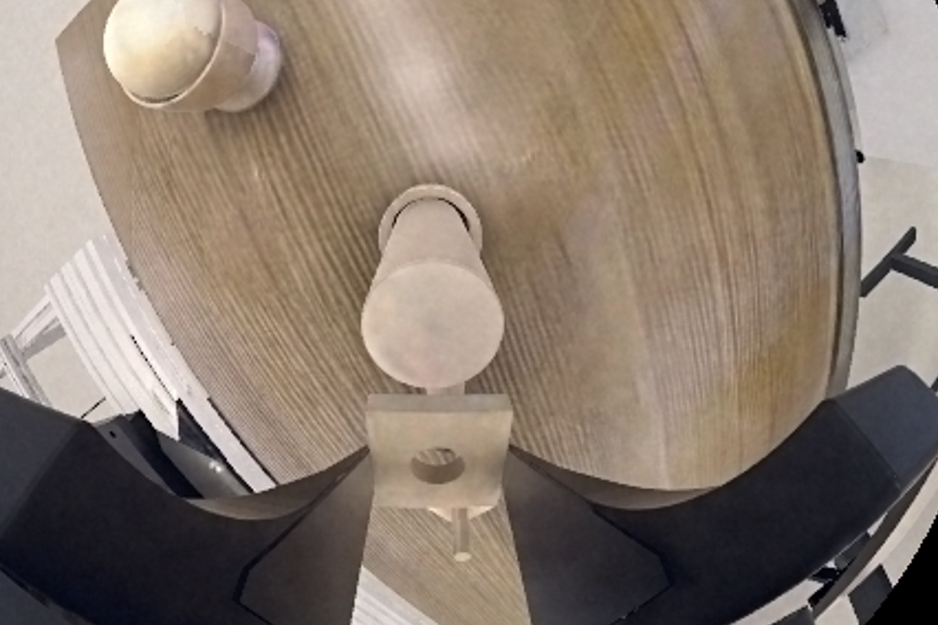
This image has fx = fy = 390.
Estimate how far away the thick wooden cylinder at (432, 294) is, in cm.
7.7
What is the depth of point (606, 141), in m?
0.15
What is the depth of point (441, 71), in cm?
14.6
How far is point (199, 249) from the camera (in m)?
0.17
